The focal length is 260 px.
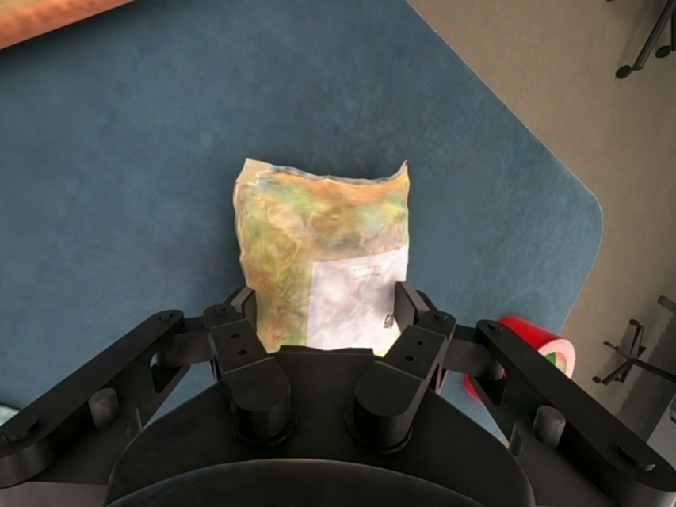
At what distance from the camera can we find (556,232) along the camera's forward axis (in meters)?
0.285

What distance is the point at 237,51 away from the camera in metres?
0.131

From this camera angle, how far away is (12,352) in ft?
0.406

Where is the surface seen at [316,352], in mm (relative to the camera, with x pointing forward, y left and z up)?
(83, 7, -32)

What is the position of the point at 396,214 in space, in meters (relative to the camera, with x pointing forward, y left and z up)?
(0.147, -0.032, 0.022)

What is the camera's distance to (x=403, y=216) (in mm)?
152

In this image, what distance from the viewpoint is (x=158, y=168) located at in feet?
0.425

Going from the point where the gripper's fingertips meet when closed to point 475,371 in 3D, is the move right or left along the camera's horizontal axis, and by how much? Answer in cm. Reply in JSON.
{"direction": "right", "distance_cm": 5.6}

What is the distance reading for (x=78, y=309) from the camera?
0.428 feet

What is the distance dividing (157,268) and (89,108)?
79 millimetres

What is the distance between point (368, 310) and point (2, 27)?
0.179 meters

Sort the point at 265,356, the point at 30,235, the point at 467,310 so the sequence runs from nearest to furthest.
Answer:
1. the point at 265,356
2. the point at 30,235
3. the point at 467,310

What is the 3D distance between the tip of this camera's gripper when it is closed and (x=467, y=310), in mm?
171

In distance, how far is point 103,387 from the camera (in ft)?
0.212

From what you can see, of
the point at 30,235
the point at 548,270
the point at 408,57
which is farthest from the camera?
the point at 548,270

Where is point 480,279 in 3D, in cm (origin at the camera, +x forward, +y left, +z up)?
(25.5, -13.6, -2.4)

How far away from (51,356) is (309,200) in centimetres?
15.7

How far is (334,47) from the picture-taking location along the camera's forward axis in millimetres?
149

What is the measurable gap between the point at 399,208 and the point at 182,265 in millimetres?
129

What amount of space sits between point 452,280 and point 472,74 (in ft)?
0.528

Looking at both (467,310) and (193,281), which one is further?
(467,310)

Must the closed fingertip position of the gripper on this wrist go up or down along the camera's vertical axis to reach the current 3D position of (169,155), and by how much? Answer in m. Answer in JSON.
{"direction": "up", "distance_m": 0.073}

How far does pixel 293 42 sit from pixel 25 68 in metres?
0.117

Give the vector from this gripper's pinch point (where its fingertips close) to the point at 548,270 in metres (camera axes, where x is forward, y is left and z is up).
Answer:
(0.145, -0.237, 0.005)

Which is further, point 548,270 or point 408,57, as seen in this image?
point 548,270

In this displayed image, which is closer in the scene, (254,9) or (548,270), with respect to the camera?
(254,9)

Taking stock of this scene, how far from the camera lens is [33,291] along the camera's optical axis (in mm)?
121
